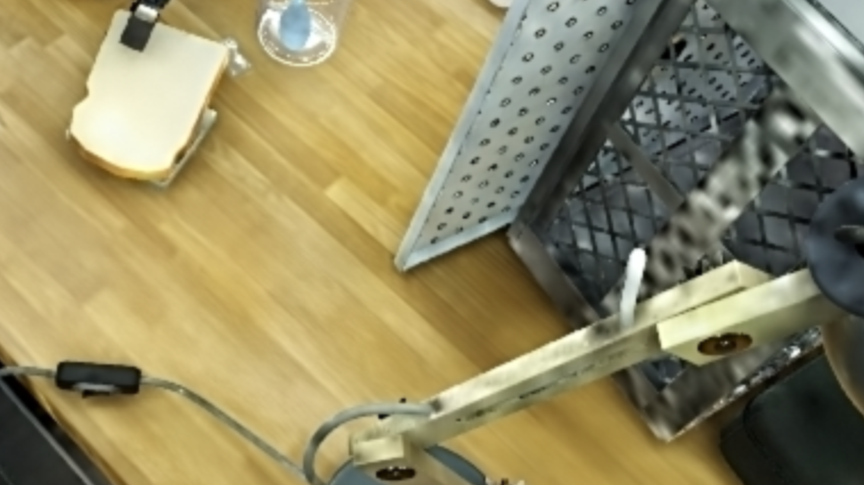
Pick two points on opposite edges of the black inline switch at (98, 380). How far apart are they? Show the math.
Actual span ≈ 6.2 cm
Edge pixels: (55, 377), (138, 384)
Span in the image = sqrt((138 - 55)^2 + (384 - 377)^2) = 83 px
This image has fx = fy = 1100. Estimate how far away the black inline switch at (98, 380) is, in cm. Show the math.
Depth = focal length * actual span / span in the image = 1100 * 6.2 / 83 = 82.2 cm
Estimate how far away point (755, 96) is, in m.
1.09
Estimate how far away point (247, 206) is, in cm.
94.8
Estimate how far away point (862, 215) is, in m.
0.40
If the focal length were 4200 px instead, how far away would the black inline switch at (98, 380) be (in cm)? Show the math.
Depth = focal length * actual span / span in the image = 4200 * 6.2 / 83 = 313.7 cm
